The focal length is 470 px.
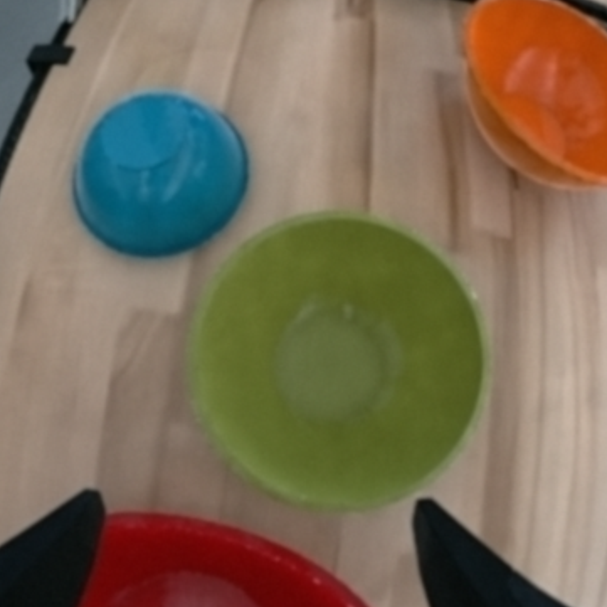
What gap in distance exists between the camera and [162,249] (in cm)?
35.2

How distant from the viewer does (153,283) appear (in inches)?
13.85

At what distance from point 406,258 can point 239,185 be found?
0.15 meters

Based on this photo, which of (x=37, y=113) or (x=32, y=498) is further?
(x=37, y=113)

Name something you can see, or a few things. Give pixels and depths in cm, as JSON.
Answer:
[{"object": "orange bowl", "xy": [515, 56], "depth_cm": 40.7}, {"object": "green bowl", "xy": [306, 365], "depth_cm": 34.5}, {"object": "blue bowl", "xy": [170, 163], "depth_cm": 30.9}]

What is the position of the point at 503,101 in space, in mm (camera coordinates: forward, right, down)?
(422, 212, -203)

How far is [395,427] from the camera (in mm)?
320

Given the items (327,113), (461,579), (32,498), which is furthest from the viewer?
(327,113)

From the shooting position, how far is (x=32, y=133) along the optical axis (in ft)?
1.21

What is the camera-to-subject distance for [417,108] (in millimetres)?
413

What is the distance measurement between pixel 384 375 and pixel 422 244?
0.11 metres

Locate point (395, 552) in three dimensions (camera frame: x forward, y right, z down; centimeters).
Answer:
(32.3, 7.1, 19.4)

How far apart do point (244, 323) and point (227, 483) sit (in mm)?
120

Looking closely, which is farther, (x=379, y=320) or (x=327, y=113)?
(x=327, y=113)

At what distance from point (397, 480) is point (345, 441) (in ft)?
0.20

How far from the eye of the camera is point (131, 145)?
30.5 cm

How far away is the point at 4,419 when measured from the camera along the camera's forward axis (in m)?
0.31

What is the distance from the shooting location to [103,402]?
0.33m
